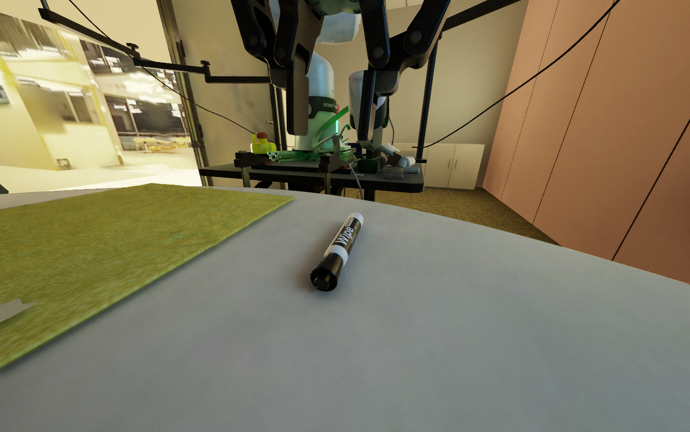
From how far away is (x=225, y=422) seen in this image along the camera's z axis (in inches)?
3.01

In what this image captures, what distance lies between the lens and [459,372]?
0.093 m

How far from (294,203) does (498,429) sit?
1.015 ft

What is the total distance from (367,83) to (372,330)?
0.139m

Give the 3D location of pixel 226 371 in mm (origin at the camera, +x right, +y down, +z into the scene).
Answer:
(-55, 71, 93)

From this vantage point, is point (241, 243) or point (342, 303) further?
point (241, 243)

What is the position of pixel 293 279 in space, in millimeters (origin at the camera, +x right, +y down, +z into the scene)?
(-39, 48, 154)

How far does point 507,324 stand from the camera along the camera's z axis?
11.8cm

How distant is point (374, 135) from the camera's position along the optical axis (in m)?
0.495

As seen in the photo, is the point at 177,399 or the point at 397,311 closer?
the point at 177,399

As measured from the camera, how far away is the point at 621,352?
102 millimetres

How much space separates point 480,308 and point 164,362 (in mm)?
175

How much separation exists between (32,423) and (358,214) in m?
0.219

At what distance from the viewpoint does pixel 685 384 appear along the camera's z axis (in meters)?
0.089

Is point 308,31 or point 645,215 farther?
point 645,215

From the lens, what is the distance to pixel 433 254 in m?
0.189

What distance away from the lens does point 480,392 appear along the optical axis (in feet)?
0.282
